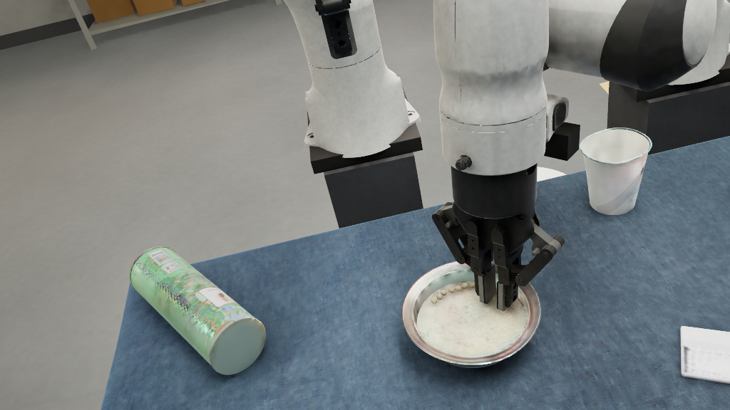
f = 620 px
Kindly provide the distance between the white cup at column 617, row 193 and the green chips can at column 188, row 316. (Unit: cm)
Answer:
50.6cm
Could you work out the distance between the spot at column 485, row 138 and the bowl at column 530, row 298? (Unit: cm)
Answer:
20.8cm
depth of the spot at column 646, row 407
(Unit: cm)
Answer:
54.9cm
